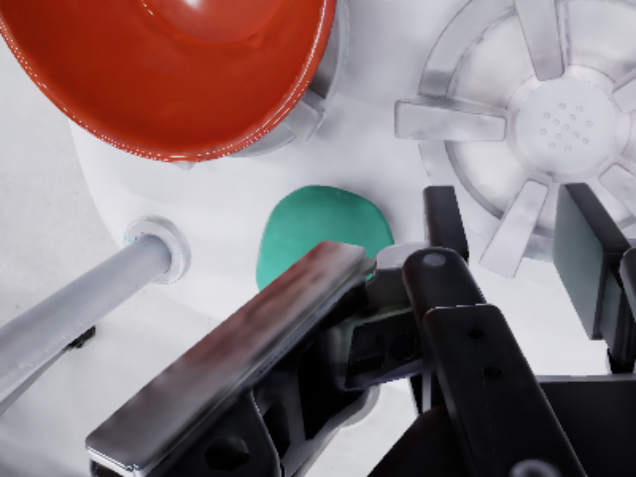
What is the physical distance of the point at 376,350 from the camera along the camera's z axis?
122mm

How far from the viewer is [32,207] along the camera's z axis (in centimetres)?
108.3

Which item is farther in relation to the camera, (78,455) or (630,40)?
(78,455)

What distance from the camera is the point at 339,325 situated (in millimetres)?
119

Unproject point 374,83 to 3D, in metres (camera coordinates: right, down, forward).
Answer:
(0.027, -0.073, 0.317)

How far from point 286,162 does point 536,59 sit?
0.462ft

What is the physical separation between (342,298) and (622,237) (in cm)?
6.0

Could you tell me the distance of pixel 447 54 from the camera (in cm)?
28.7

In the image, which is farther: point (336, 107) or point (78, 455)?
point (78, 455)

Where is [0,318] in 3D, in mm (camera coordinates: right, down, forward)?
(-566, 144, 1235)

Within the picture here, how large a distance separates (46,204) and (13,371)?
821 mm

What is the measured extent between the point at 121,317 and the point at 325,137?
2.792 feet

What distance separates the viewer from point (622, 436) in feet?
0.28

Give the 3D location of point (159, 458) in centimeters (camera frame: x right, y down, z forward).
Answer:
(-1.9, 2.6, 8.1)

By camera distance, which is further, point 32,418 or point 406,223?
point 32,418

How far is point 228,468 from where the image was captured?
88mm

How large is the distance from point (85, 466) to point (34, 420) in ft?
0.43

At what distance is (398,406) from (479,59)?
73.9 cm

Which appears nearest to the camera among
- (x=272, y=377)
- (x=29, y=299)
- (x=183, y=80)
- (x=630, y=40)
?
(x=272, y=377)

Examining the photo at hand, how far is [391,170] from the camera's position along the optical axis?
1.087 feet

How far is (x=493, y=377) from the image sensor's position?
3.53 inches

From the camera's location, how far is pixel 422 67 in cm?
30.4

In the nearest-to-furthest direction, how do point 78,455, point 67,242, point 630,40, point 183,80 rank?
1. point 630,40
2. point 183,80
3. point 67,242
4. point 78,455
